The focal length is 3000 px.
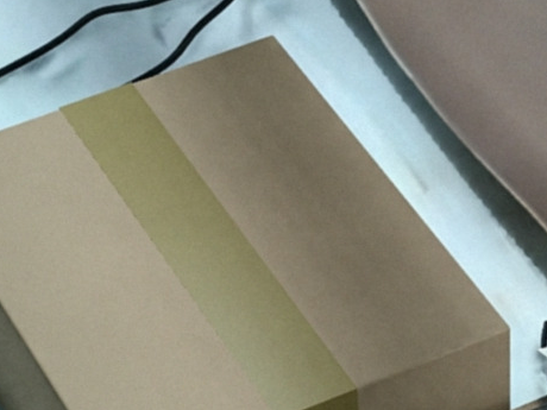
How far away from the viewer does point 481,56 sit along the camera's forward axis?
189.7cm

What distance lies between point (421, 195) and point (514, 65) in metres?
0.121

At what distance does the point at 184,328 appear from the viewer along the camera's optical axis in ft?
5.233

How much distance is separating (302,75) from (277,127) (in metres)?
0.048

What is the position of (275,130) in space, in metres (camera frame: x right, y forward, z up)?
(0.001, 1.711, 0.043)

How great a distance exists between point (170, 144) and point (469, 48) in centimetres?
27.7

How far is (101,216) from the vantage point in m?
1.665

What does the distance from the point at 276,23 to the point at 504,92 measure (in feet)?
0.577

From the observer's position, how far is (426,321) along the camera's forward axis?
158.8 centimetres

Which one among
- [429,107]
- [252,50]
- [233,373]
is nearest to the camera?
[233,373]

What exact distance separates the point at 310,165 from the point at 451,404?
17.3cm

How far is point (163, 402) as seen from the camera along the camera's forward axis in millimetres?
1555

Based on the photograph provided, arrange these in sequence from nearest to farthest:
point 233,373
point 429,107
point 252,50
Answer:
point 233,373 → point 252,50 → point 429,107

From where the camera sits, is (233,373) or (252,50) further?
(252,50)

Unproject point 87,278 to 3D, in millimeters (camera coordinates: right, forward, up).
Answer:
(-101, 1628, -40)

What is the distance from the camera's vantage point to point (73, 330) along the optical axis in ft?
5.244

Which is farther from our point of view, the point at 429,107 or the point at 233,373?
the point at 429,107

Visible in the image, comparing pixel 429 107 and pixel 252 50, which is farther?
pixel 429 107

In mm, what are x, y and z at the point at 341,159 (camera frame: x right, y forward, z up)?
(39, 1689, 25)

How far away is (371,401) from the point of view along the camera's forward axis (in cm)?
156.6

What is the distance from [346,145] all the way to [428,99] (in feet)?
0.564

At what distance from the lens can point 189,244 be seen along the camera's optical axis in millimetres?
1644

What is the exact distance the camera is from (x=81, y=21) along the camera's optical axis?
6.436 ft
